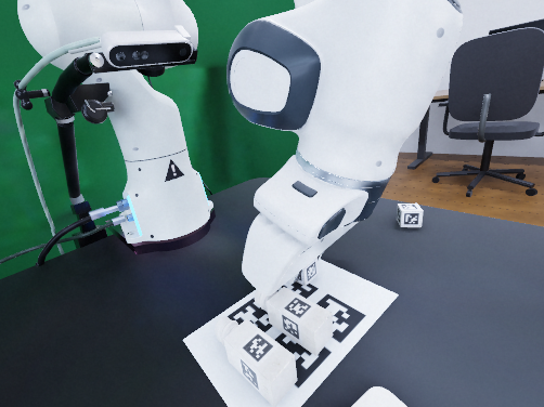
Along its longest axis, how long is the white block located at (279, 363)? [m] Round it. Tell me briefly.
0.09 m or so.
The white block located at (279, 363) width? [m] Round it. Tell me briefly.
The white block located at (279, 363): about 0.04 m.
